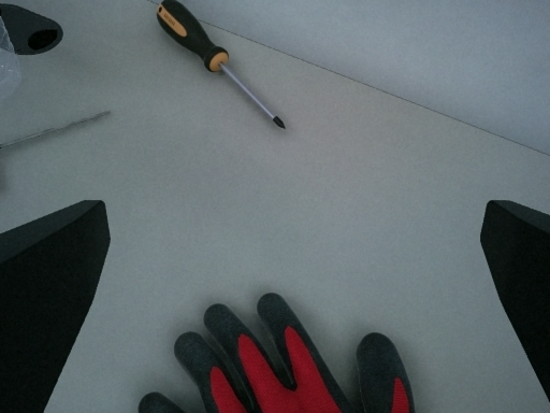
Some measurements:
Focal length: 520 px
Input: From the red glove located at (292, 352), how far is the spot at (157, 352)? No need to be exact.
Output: approx. 9 cm
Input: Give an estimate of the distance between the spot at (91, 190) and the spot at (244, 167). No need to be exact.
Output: approx. 13 cm
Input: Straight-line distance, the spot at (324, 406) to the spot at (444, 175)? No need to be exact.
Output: approx. 25 cm
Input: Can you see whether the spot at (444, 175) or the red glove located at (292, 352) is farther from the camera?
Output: the spot at (444, 175)
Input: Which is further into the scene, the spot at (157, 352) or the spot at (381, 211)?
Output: the spot at (381, 211)
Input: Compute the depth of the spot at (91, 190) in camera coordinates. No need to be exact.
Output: approx. 43 cm
